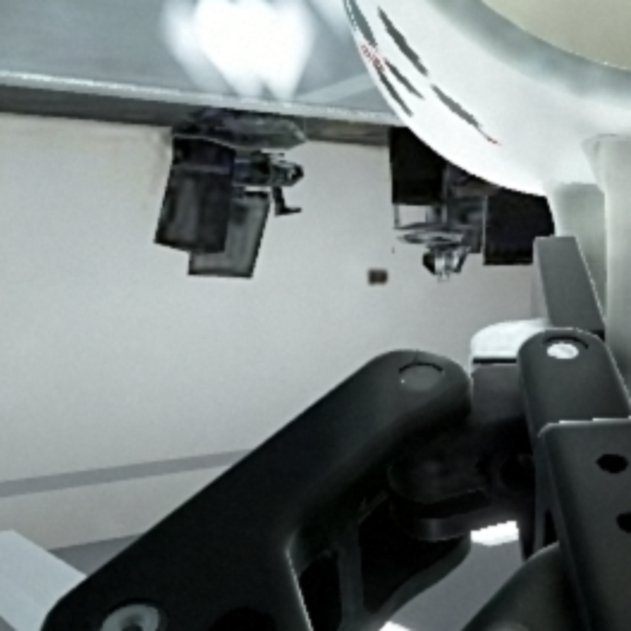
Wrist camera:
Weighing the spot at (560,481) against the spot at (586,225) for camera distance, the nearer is the spot at (560,481).
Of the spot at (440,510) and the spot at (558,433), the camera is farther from the spot at (440,510).
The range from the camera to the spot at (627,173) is 12 centimetres.
